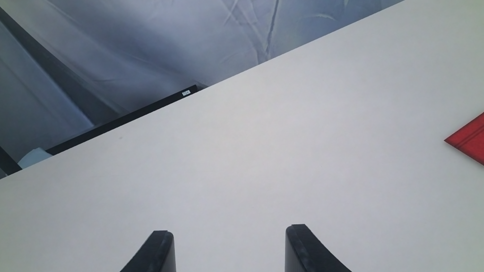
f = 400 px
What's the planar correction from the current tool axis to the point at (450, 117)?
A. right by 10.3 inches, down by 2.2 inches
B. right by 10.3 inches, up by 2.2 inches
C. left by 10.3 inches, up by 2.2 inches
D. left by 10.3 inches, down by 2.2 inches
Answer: A.
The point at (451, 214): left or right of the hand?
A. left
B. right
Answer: B.
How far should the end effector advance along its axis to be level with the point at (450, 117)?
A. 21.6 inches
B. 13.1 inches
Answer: B.
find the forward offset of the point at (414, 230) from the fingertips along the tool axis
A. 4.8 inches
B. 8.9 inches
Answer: B.
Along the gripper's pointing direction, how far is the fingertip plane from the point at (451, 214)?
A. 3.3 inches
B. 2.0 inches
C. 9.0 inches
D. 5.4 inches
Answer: C.
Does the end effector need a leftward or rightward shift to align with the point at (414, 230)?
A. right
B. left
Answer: A.
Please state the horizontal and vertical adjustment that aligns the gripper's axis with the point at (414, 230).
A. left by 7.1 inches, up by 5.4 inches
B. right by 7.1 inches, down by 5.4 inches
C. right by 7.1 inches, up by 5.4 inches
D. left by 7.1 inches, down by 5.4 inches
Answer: B.
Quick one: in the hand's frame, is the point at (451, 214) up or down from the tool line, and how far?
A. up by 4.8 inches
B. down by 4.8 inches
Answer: B.
